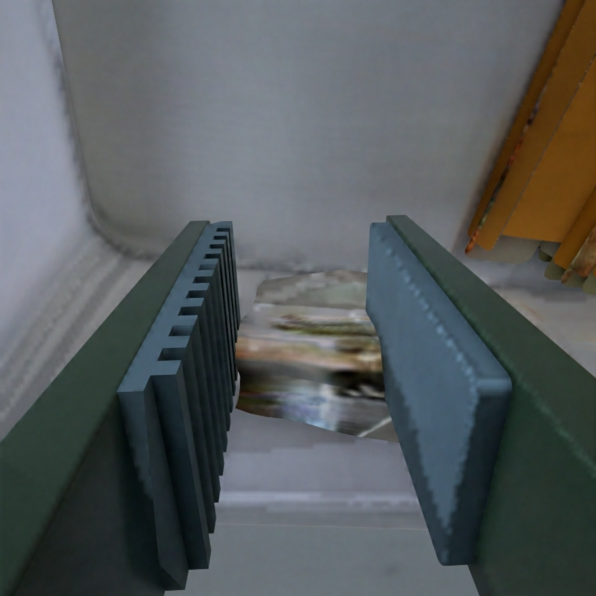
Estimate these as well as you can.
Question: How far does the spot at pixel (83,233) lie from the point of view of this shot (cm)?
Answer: About 15.3 cm.

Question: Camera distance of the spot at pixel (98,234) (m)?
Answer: About 0.158 m.

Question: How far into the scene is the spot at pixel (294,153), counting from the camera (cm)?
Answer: About 14.3 cm.

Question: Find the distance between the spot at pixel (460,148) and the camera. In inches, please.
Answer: About 5.6 in.

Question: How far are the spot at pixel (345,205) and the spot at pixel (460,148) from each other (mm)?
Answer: About 41 mm.

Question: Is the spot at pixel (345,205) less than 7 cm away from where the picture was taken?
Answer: No.

